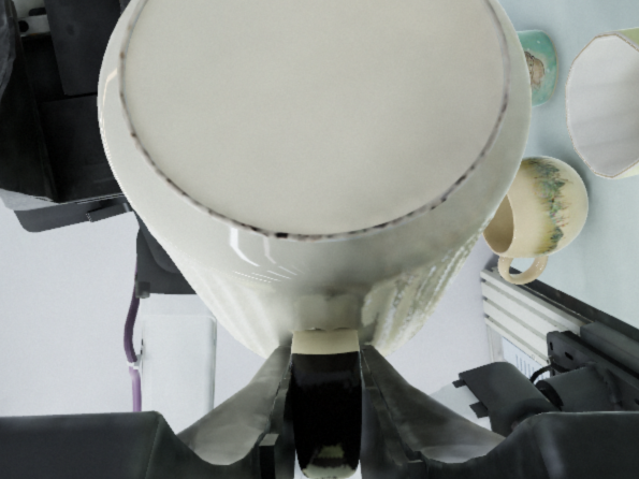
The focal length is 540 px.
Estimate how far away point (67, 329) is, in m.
0.733
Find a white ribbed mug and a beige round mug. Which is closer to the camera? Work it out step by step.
White ribbed mug: at (333, 72), depth ≈ 10.1 cm
Beige round mug: at (531, 226), depth ≈ 51.0 cm
Comparison: 10.1 < 51.0
Closer: white ribbed mug
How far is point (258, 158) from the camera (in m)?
0.095
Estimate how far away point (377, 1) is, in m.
0.106
